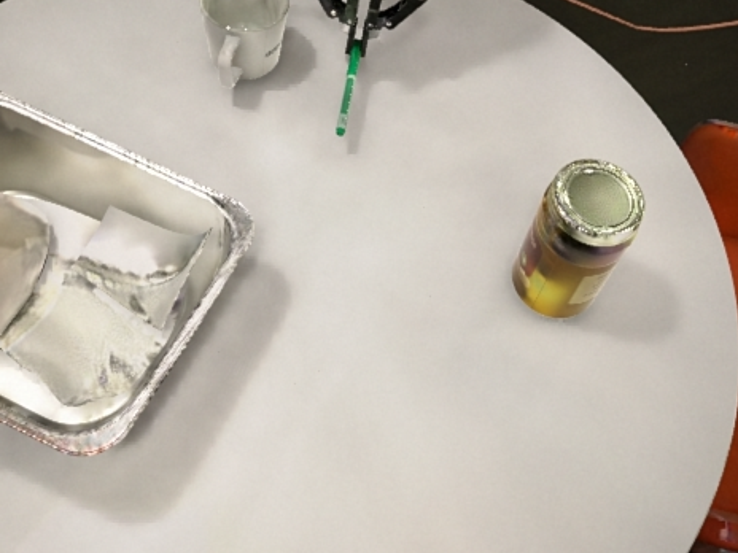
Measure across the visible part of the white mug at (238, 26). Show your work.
True span ≈ 8.9 cm
Edges: (205, 34), (286, 16)
Span in the image = √((286 − 205)² + (34 − 16)²) = 83 px
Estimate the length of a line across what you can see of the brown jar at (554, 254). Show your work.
True span ≈ 8.5 cm
Edges: (523, 238), (605, 281)
Span in the image = √((605 − 523)² + (281 − 238)²) = 93 px
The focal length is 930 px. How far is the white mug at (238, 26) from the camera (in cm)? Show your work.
Depth = focal length × true span / span in the image = 930 × 8.9 / 83 = 99.7 cm
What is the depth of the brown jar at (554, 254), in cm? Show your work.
Depth = focal length × true span / span in the image = 930 × 8.5 / 93 = 85.0 cm
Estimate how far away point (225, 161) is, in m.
0.974
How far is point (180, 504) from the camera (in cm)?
77.4
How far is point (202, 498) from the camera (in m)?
0.779
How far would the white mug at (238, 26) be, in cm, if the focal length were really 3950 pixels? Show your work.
Depth = focal length × true span / span in the image = 3950 × 8.9 / 83 = 423.6 cm
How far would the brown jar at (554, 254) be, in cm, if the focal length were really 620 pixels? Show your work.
Depth = focal length × true span / span in the image = 620 × 8.5 / 93 = 56.7 cm
